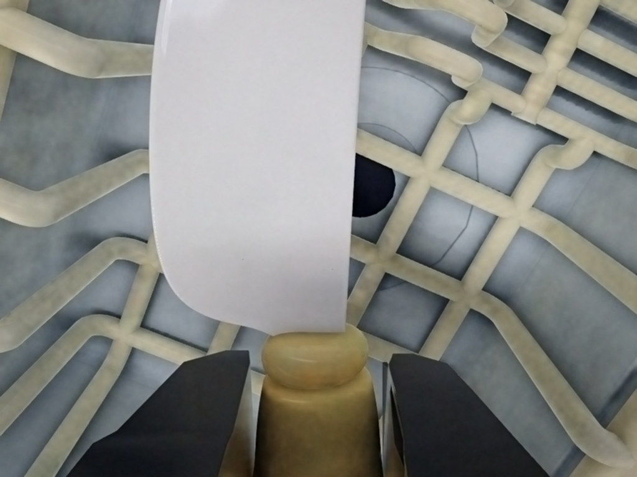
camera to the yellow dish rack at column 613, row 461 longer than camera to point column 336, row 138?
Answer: yes
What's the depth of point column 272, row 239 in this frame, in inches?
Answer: 2.9
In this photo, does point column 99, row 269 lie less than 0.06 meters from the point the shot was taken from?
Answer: no
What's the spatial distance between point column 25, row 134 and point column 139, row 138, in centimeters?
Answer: 3.5
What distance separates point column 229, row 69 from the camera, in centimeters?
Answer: 6.3
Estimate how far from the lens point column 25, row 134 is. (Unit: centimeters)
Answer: 10.4
